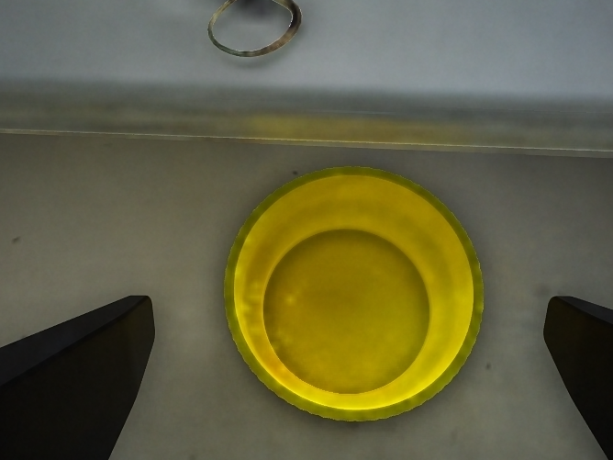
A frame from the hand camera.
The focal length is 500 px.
point (284,31) vs point (306,214) farther: Point (306,214)
distance from camera to the yellow cup @ (350,312): 14.1 centimetres
less depth (point (368,82) vs point (222,308)): Point (368,82)
